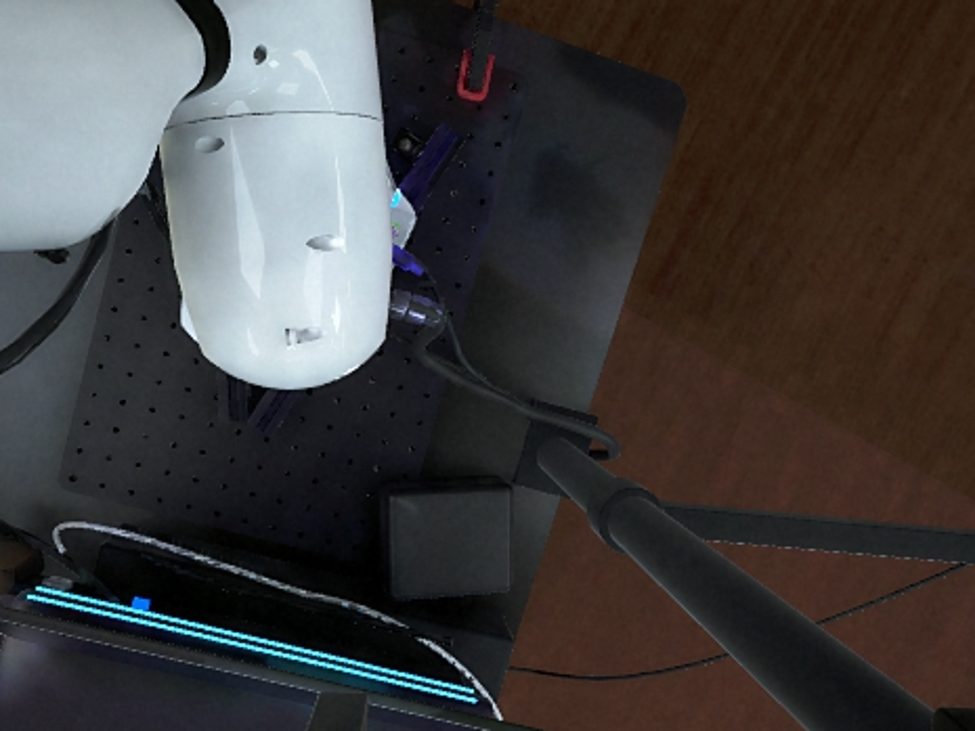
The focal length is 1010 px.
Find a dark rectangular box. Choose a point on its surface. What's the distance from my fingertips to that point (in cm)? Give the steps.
Where the fingertips would meet: pixel (632, 721), depth ≈ 16.8 cm
Dark rectangular box: pixel (432, 551), depth ≈ 88.2 cm
Forward = object depth - fingertip depth = 88.2 - 16.8 = 71.4 cm
Right of the fingertips ≈ -6.8 cm
Down from the fingertips ≈ 5.7 cm
Distance = sqrt(forward^2 + right^2 + down^2) = sqrt(71.4^2 + (-6.8)^2 + 5.7^2) = 71.9 cm
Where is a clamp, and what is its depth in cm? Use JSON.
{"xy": [470, 84], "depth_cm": 85.9}
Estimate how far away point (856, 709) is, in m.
0.347
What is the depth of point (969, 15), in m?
1.762
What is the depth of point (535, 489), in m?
0.932
